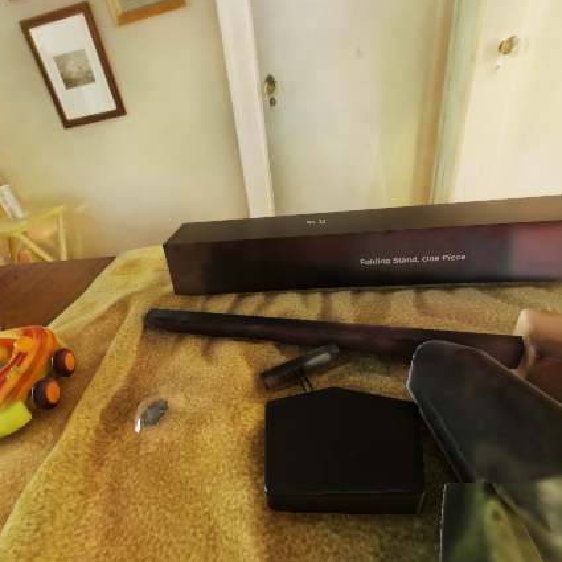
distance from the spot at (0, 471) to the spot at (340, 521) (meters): 0.254
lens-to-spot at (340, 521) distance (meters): 0.197
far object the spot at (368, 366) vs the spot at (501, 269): spot at (501, 269)
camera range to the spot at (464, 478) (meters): 0.201
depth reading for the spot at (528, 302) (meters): 0.368
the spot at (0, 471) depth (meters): 0.240
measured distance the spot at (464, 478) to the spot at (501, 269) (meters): 0.259
